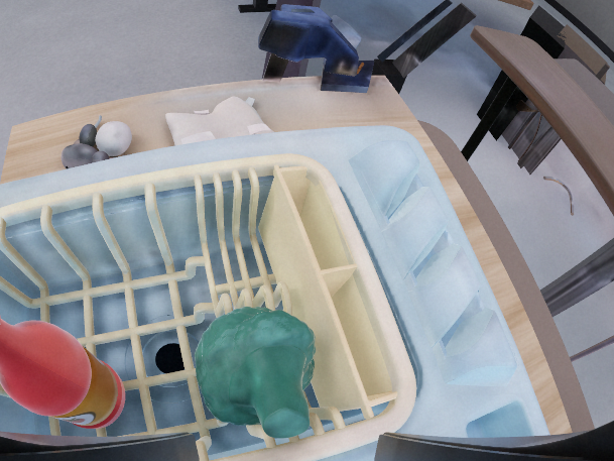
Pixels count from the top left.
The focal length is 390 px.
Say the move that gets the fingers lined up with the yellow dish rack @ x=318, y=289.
right by 0.5 inches and up by 0.7 inches
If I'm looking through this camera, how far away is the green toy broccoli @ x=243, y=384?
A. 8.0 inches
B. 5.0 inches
B
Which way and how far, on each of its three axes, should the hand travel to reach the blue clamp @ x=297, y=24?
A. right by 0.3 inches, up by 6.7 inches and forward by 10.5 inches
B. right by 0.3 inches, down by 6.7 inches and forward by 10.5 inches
A
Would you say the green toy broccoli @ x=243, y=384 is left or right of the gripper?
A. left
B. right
A
